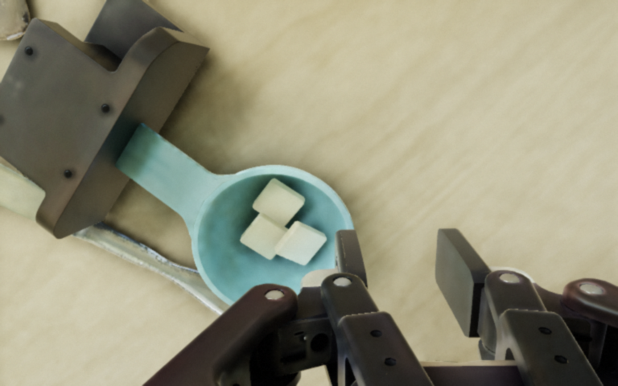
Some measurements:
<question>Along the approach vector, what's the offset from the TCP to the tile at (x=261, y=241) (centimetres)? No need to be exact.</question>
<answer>5 centimetres</answer>
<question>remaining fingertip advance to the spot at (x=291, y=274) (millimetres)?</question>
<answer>49 millimetres</answer>
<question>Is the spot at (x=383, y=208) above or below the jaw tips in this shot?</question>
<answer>above</answer>
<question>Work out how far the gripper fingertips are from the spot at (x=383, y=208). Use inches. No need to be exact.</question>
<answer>2 inches</answer>
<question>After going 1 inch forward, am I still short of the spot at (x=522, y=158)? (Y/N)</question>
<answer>Y</answer>
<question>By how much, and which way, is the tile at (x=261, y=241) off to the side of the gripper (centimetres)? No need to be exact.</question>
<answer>left: 6 centimetres</answer>
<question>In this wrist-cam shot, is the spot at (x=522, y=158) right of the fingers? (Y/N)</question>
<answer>Y</answer>
